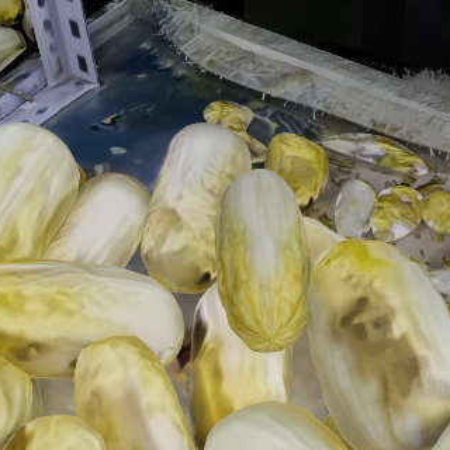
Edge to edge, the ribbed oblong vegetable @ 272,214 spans 2.4 inches.
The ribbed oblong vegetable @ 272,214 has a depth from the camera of 22.0 inches.
